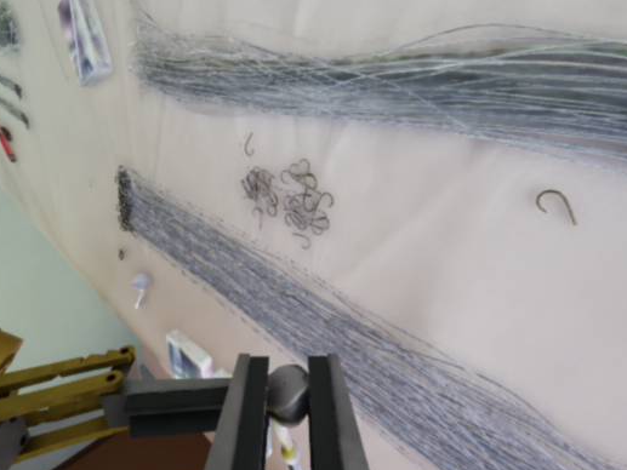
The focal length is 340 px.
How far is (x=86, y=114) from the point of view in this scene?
38.5 cm

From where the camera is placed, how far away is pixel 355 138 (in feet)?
0.574

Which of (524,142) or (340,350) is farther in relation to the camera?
(340,350)

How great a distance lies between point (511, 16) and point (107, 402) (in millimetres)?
234

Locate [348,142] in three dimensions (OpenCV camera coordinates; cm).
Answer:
(1.8, -4.9, 17.8)

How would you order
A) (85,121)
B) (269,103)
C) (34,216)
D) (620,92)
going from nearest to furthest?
(620,92) → (269,103) → (85,121) → (34,216)

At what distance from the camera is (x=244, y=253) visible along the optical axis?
261 mm

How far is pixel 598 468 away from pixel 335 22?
0.228 m

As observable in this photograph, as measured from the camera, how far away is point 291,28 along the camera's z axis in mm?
178

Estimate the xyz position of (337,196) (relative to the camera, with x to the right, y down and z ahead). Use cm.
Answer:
(1.3, -2.2, 19.3)

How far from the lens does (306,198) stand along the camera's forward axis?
0.208m

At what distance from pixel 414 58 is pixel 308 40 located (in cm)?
6.1

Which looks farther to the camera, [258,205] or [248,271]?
[248,271]

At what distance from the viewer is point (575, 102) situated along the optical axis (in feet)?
0.381

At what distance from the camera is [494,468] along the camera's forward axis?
0.180m

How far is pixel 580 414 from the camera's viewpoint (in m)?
0.150

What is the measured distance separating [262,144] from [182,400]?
154 mm
